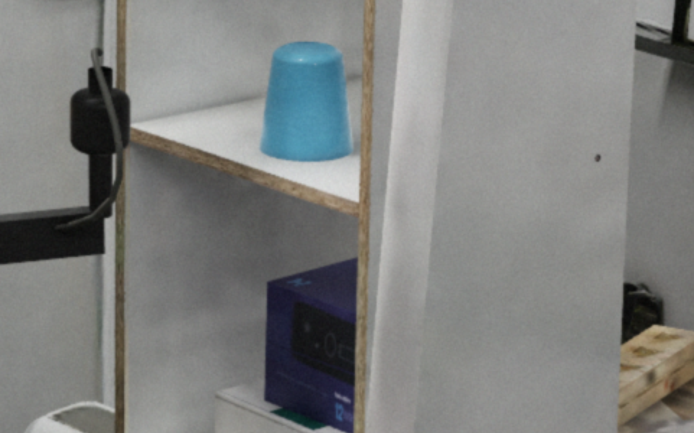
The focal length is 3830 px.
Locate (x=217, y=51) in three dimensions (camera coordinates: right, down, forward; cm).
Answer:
(-11.0, -14.0, 323.2)

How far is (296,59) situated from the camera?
10.095ft

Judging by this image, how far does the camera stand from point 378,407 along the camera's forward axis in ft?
8.583

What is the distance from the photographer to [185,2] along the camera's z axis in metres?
3.195

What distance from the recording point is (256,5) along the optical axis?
3250 millimetres

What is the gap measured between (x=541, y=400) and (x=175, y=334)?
13.04 inches

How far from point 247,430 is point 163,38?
336mm

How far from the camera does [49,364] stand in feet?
15.010

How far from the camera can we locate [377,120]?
9.699 feet

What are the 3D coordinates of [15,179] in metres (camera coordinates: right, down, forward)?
(-0.388, -0.043, 4.473)

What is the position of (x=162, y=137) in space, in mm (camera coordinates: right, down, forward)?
(-152, -65, 3149)

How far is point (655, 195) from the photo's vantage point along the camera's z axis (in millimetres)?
4333

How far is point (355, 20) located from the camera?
10.947 ft

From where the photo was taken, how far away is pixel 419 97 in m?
2.532
